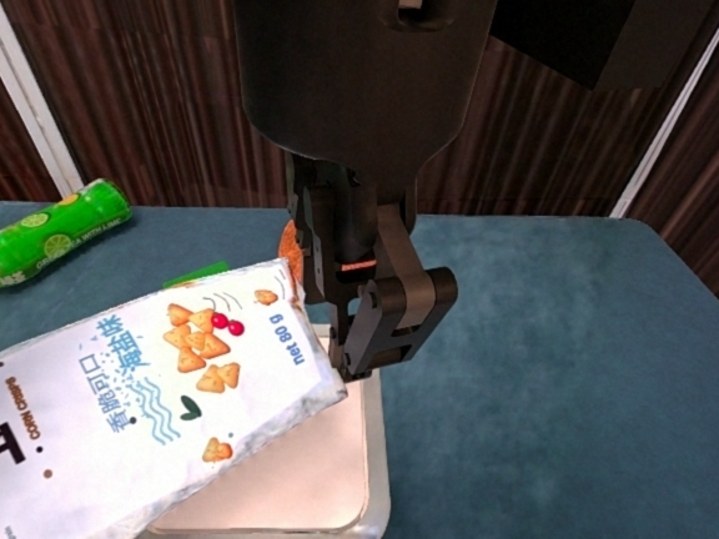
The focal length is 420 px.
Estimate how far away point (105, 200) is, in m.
0.583
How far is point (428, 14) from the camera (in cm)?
10.0
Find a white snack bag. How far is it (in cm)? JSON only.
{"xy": [96, 408], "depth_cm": 17.3}
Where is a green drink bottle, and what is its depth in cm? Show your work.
Location: (4, 267)
Opposite edges: (33, 213), (56, 259)
Size in pixels = √((56 - 33)² + (259 - 213)²) = 51 px
Actual size ≈ 6.5 cm
Distance from the camera = focal length · actual size / size in pixels = 420 · 6.5 / 51 = 53.5 cm
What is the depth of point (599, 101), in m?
0.690
